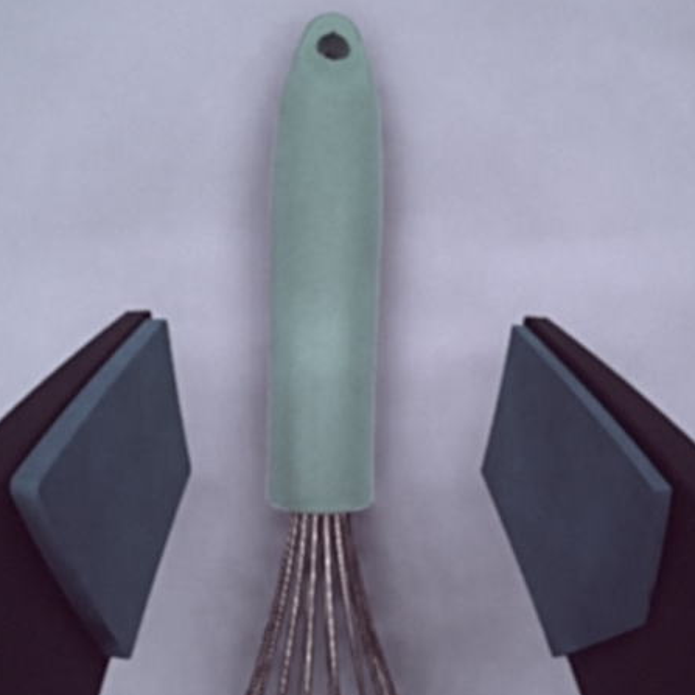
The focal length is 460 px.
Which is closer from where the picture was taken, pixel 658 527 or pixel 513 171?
pixel 658 527

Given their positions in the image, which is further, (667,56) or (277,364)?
(667,56)

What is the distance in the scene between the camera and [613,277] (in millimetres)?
117

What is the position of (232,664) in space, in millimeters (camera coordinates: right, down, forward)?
(-32, 89, 104)

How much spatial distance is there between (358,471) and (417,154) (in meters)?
0.083

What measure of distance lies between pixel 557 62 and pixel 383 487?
14.3cm

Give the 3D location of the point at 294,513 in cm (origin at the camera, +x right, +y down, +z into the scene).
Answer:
(-1.1, 3.3, 8.7)

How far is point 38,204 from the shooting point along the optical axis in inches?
4.25

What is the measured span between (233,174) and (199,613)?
11.7cm

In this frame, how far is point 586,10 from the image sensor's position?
0.124 meters

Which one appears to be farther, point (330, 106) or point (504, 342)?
point (504, 342)

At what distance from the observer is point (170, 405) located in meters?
0.065

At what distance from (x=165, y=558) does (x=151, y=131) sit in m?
0.117

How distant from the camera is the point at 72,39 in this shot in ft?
0.365

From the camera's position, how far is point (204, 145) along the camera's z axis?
11.2cm

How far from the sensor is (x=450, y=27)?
0.119 m

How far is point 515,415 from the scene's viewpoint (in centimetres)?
6.4

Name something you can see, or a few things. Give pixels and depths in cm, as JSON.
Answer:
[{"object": "whisk", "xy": [330, 150], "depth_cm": 8.9}]
